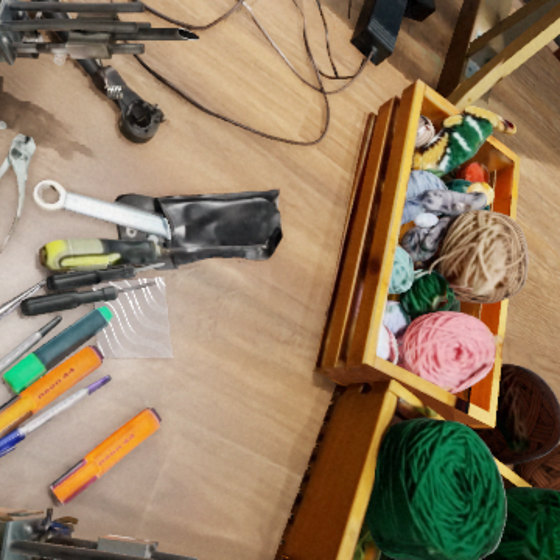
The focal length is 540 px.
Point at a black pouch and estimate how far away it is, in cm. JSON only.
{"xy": [185, 229], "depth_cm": 60.3}
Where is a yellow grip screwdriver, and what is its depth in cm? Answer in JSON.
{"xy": [53, 257], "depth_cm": 51.3}
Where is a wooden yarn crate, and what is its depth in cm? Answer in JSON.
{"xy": [321, 511], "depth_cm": 56.4}
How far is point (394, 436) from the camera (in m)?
0.56
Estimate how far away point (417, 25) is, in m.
0.95
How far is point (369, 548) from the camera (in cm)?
58.8
